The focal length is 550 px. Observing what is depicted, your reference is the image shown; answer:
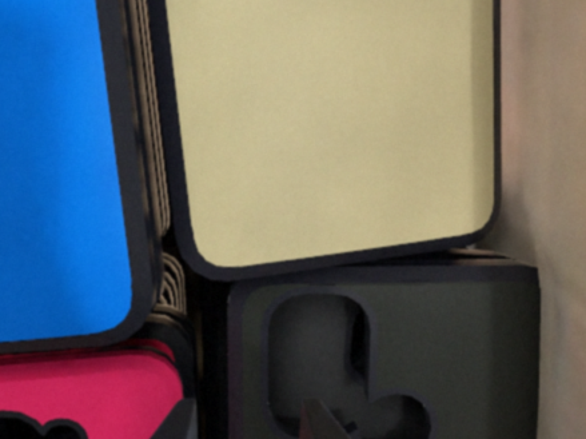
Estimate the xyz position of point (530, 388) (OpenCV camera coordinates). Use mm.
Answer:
(56, 40, 133)

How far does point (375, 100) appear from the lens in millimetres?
116

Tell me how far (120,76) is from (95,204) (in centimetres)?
2.3

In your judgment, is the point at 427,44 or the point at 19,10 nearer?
the point at 19,10

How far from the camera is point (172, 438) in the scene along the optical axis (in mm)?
83

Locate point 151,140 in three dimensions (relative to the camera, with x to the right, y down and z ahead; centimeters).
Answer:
(-4.7, -2.6, 18.0)

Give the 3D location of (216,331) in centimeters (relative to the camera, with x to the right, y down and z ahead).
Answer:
(-2.0, 3.0, 14.7)

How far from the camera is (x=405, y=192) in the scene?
0.12 meters

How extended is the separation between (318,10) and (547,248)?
0.07m

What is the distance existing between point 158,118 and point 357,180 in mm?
108

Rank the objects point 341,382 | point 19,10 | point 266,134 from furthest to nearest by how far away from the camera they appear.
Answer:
point 341,382, point 266,134, point 19,10

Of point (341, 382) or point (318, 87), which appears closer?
point (318, 87)

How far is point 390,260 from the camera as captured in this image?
0.13m

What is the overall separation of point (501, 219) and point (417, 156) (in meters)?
0.04

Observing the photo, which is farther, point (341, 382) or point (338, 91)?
point (341, 382)

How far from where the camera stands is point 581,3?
10.5 centimetres

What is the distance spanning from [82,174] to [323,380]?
78mm

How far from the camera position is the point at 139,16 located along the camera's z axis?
0.18 m

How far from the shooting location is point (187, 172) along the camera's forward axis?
0.362 feet

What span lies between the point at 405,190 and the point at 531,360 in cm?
5.2

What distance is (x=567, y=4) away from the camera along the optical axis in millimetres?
110

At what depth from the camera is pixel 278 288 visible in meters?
0.12

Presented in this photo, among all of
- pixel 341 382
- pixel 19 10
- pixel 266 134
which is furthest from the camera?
pixel 341 382
